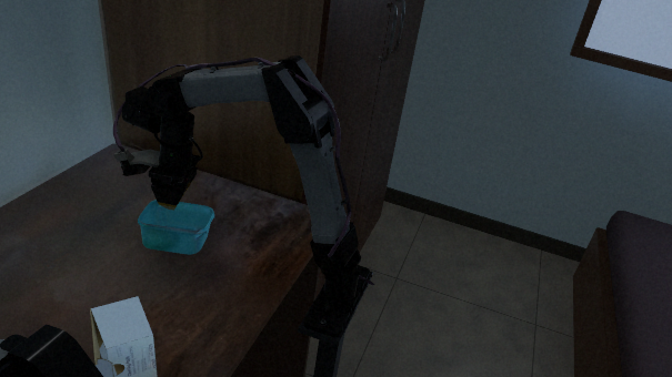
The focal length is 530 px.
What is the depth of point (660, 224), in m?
2.155
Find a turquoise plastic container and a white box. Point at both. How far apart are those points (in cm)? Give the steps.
Turquoise plastic container: at (186, 236), depth ~ 105.8 cm
White box: at (133, 334), depth ~ 78.3 cm
Offset across the image ~ 12.6 cm
Depth offset = 105.8 - 78.3 = 27.5 cm
Distance = sqrt(offset across the image**2 + depth offset**2) = sqrt(12.6**2 + 27.5**2) = 30.2 cm
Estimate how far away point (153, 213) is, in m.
1.118
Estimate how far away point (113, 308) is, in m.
0.816
